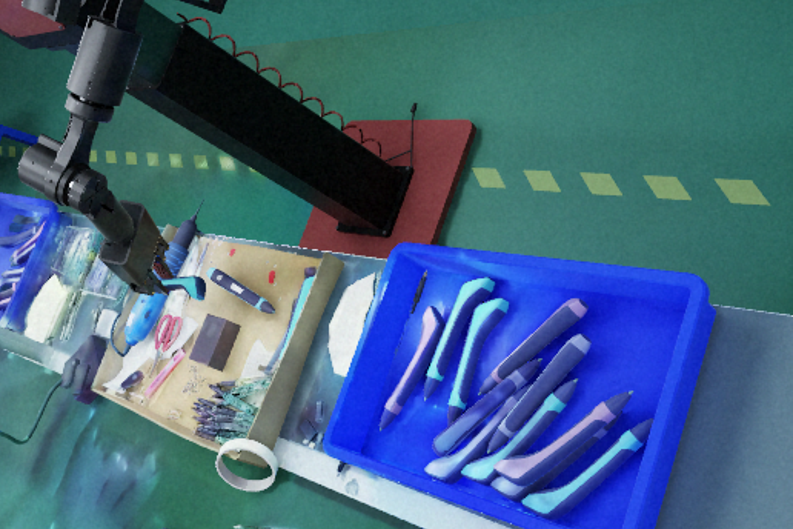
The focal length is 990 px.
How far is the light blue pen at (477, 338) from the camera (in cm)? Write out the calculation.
Real size ≈ 15.3 cm
Opposite edges: (447, 411), (495, 298)
Size in pixels = √((495 - 447)² + (411 - 298)²) = 123 px
Distance from the camera = focal length · real size / size in pixels = 990 · 15.3 / 123 = 123.1 cm
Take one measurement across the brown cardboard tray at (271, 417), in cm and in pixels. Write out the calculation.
Real size ≈ 33.7 cm
Opposite edges: (176, 433), (248, 244)
Size in pixels = √((248 - 176)² + (433 - 244)²) = 202 px
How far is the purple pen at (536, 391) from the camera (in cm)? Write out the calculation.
Real size ≈ 17.1 cm
Opposite edges: (488, 446), (586, 336)
Size in pixels = √((586 - 488)² + (446 - 336)²) = 147 px
Distance from the camera = focal length · real size / size in pixels = 990 · 17.1 / 147 = 115.2 cm
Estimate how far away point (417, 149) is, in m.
2.516
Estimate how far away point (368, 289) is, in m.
1.423
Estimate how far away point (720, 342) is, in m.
1.031
